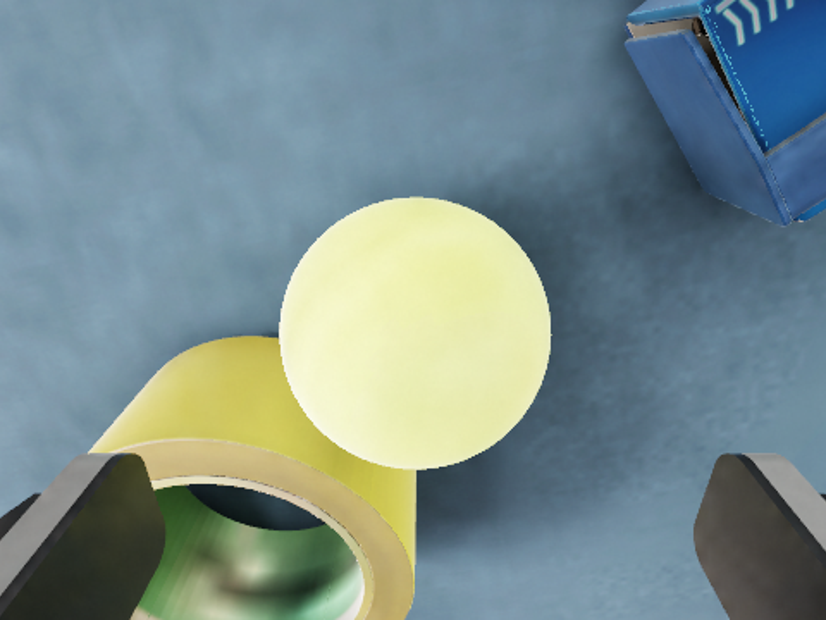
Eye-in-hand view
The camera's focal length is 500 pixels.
> Point x=597, y=524 right of the gripper? Answer yes or no.
yes
> Point x=573, y=531 right of the gripper? Answer yes or no.
yes
> Teleop check — nudging the hand 5.3 cm forward, would it still be short of point x=573, y=531? Answer yes or no.
yes
> how far ahead along the gripper direction is point x=597, y=524
I need it in centimetres.
8
